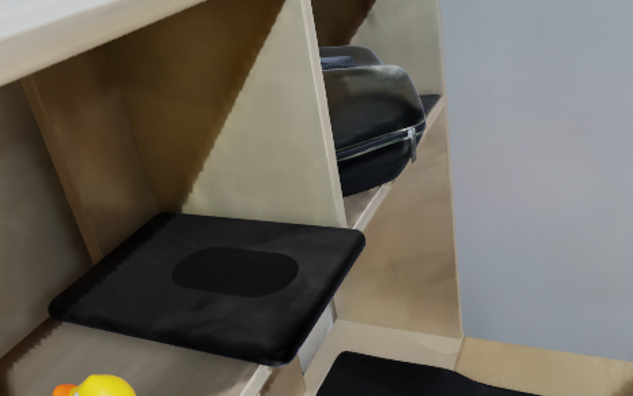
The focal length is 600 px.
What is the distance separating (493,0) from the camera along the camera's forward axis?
114.9cm

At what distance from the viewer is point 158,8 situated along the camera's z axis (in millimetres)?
316

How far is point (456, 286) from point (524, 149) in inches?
15.06

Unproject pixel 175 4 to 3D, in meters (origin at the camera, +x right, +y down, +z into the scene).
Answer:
(-0.077, -0.106, 0.327)

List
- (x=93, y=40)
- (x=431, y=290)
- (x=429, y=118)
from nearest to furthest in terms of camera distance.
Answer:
(x=93, y=40), (x=429, y=118), (x=431, y=290)

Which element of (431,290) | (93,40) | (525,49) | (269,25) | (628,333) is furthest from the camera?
(628,333)

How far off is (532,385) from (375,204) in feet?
1.828

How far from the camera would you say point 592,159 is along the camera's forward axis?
121.9 cm

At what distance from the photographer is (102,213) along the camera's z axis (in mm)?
598

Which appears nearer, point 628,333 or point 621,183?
point 621,183

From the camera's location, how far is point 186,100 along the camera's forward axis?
1.906 ft

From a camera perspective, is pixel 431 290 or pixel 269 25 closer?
pixel 269 25

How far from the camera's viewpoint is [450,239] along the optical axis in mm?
1011

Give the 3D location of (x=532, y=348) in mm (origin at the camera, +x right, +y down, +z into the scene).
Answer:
(387, 270, 1084)

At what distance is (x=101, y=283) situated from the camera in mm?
554

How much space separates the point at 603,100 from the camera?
1.158 meters

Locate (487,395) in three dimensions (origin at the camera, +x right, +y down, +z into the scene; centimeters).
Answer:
(28.3, 32.7, 100.1)

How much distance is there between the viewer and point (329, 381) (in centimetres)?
106.1

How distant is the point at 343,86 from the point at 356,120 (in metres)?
0.036

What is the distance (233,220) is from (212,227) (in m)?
0.023

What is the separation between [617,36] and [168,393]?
1.025 meters

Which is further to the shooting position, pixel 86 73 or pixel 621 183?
pixel 621 183

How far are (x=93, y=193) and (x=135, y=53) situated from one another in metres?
0.142
